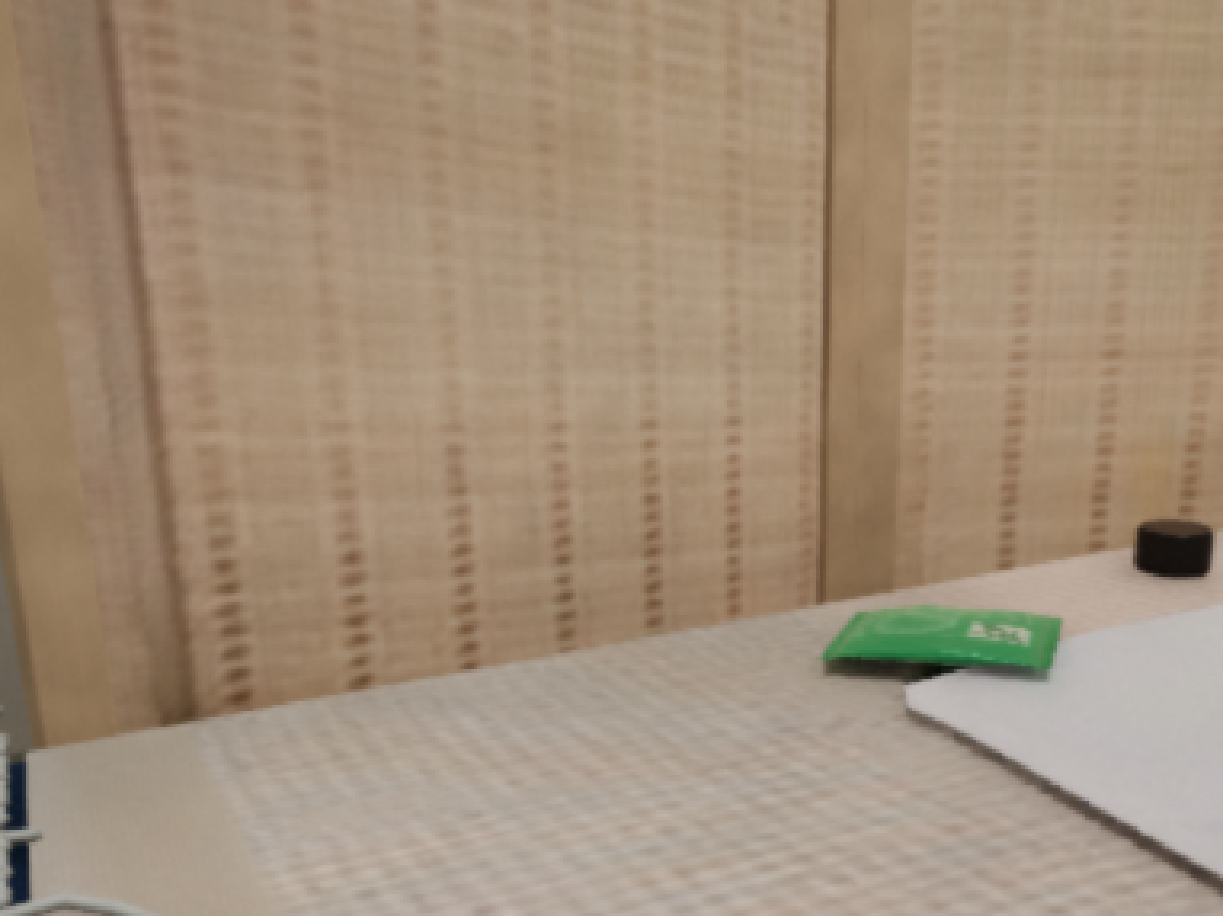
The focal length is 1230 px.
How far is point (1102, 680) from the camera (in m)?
0.48
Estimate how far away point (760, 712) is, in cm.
47.8
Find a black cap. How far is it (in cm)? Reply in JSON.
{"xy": [1186, 558], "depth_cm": 61.2}
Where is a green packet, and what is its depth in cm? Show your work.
Position in the image: (1029, 629)
Edges: (842, 630), (1056, 641)
Apparent size = sqrt((1056 - 842)^2 + (641 - 630)^2) = 214 px
Physical size ≈ 8.8 cm
Depth = focal length * physical size / apparent size = 1230 * 8.8 / 214 = 50.6 cm
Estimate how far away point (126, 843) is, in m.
0.40
